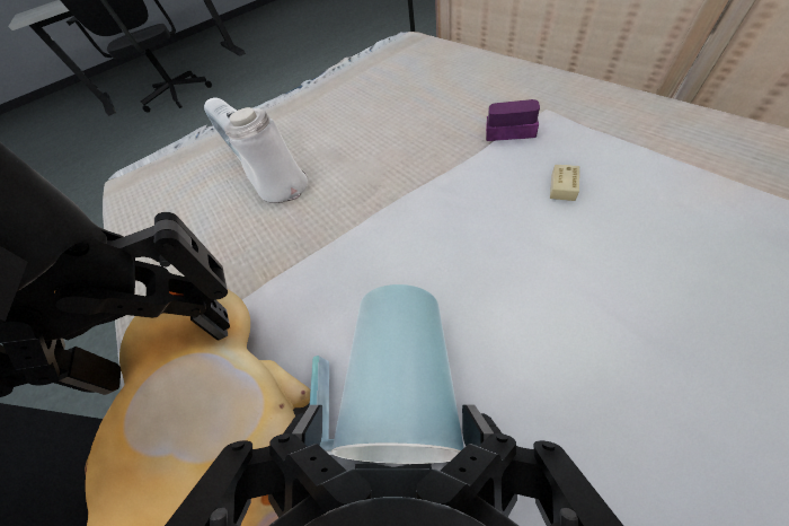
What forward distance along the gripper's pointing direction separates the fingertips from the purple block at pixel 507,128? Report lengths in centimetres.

18 cm

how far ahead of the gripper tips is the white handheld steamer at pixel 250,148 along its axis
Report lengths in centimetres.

14 cm

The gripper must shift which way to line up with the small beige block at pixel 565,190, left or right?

right

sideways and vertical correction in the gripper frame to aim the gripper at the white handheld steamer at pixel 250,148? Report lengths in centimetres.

left by 17 cm, then up by 24 cm

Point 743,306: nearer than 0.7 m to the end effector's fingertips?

yep

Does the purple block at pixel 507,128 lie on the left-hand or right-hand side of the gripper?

right

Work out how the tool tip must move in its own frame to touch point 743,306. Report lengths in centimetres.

right by 27 cm, then up by 7 cm, then forward by 4 cm

